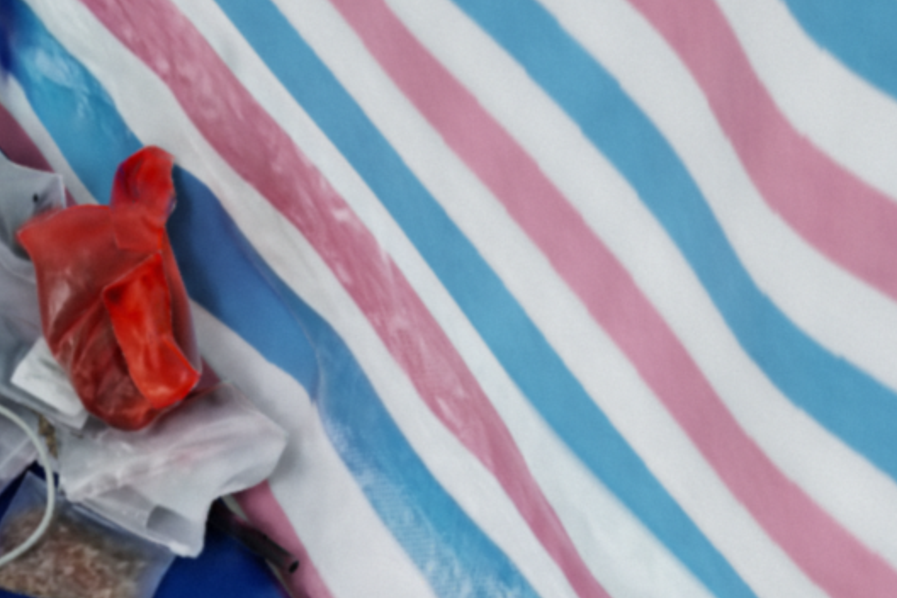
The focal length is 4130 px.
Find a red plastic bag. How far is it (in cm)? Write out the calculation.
Location: (109, 281)
Edge pixels: (37, 301), (183, 282)
Size in pixels = sqrt((183 - 37)^2 + (301 - 282)^2) = 147 px
True size: about 10.1 cm
Distance from the camera = focal length * true size / size in pixels = 4130 * 10.1 / 147 = 283.8 cm
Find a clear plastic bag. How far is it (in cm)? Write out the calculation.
Location: (169, 495)
Edge pixels: (66, 498), (280, 455)
Size in pixels = sqrt((280 - 66)^2 + (498 - 455)^2) = 218 px
True size: about 14.4 cm
Distance from the camera = focal length * true size / size in pixels = 4130 * 14.4 / 218 = 272.8 cm
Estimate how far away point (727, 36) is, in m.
2.046
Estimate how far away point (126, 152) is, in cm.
282.7
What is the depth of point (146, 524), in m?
2.694
